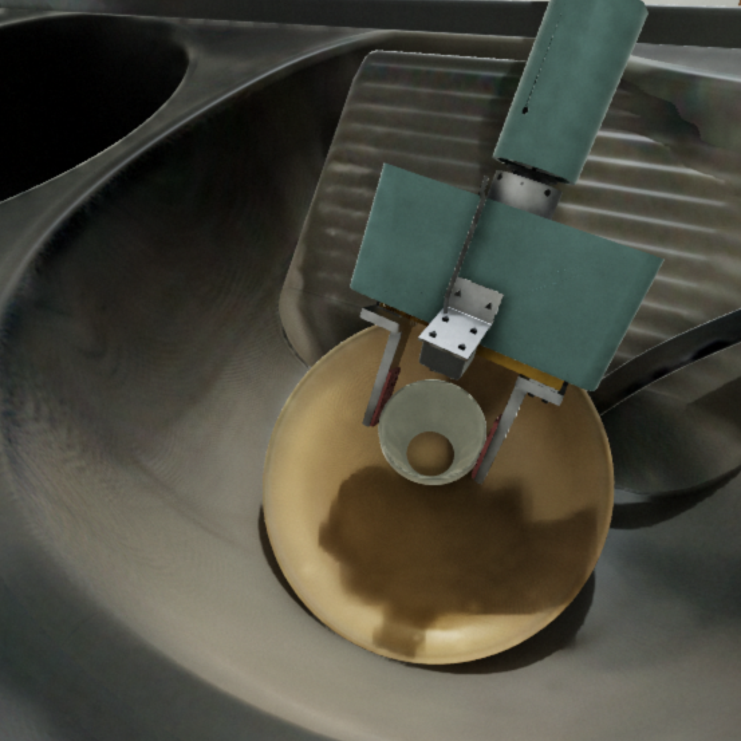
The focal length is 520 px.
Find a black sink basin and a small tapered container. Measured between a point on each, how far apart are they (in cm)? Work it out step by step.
Black sink basin: at (28, 113), depth ≈ 69.3 cm
Small tapered container: at (441, 408), depth ≈ 36.6 cm
Gap across the image ≈ 62.7 cm
Depth gap = 69.3 − 36.6 = 32.7 cm
Total distance = √(gap across the image² + depth gap²) = √(62.7² + 32.7²) = 70.7 cm
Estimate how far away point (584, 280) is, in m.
0.260
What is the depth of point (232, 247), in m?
0.461
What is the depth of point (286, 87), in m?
0.461
